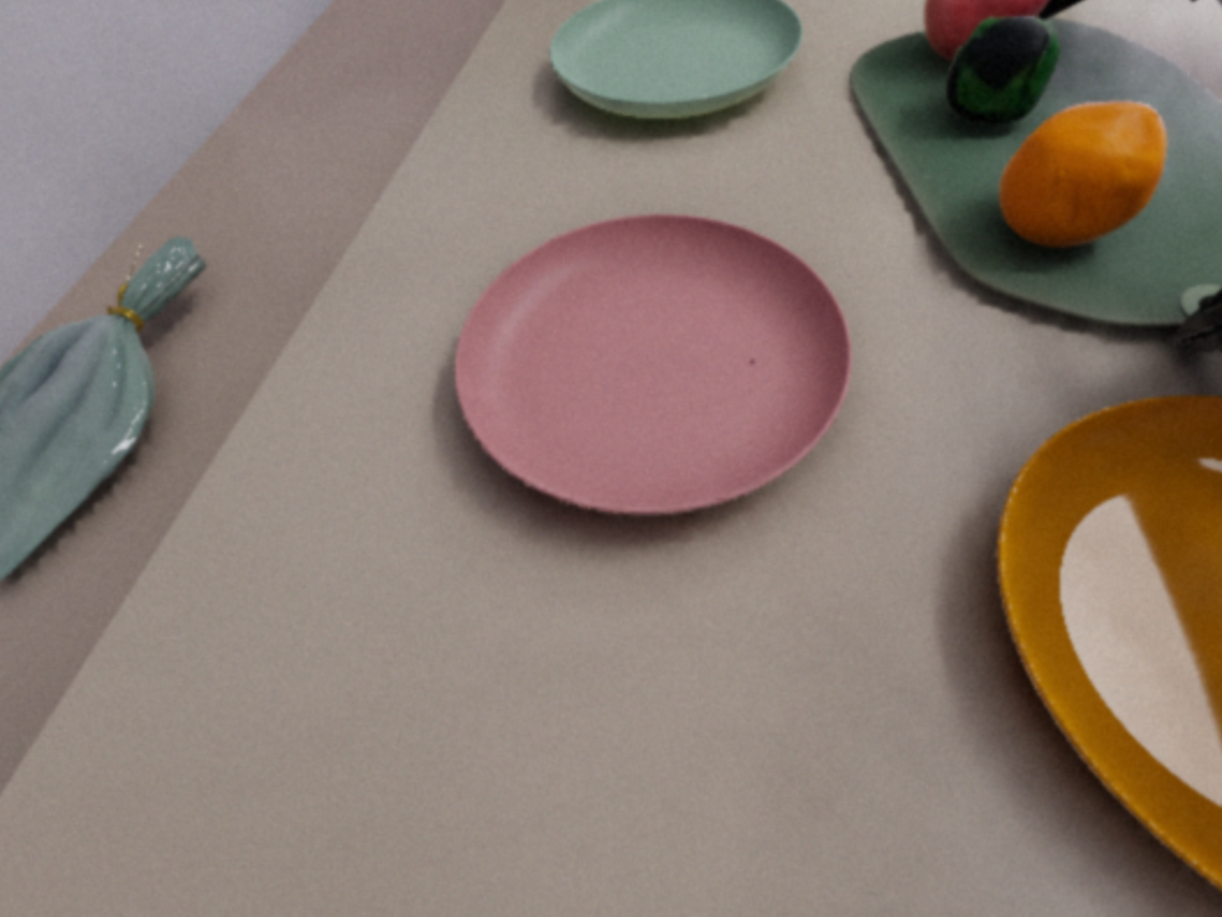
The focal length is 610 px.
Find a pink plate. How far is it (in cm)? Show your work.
Pixel: (679, 420)
Endpoints: (455, 363), (851, 363)
Size in pixels = 851 - 455 = 396 px
True size ≈ 19.1 cm
Distance = focal length × true size / size in pixels = 610 × 19.1 / 396 = 29.4 cm
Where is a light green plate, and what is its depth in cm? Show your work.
Pixel: (653, 35)
Endpoints: (548, 54), (796, 54)
Size in pixels = 796 - 548 = 248 px
True size ≈ 18.6 cm
Distance = focal length × true size / size in pixels = 610 × 18.6 / 248 = 45.8 cm
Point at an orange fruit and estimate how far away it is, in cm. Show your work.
Pixel: (1116, 160)
Endpoints: (1083, 104), (1083, 243)
Size in pixels = 243 - 104 = 139 px
True size ≈ 6.5 cm
Distance = focal length × true size / size in pixels = 610 × 6.5 / 139 = 28.5 cm
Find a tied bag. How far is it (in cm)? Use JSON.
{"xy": [35, 459], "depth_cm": 29.8}
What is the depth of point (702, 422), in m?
0.29
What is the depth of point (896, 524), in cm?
25.7
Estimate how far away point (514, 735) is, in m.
0.23
